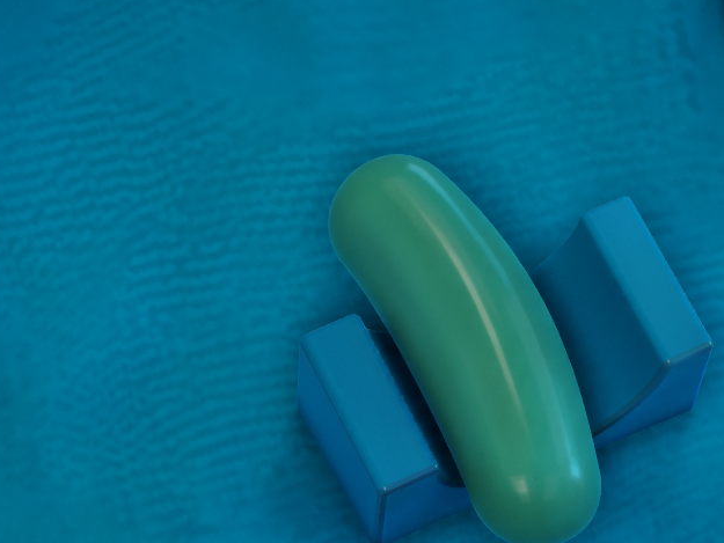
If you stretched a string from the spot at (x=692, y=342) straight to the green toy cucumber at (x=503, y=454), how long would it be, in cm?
3.8
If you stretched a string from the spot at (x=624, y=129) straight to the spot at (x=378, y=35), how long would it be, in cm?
4.6
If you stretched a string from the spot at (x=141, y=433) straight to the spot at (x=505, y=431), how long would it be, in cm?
6.9
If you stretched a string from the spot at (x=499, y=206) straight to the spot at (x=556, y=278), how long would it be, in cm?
2.7
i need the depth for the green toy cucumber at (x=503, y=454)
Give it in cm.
52.0
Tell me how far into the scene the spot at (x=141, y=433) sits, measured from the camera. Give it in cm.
55.6
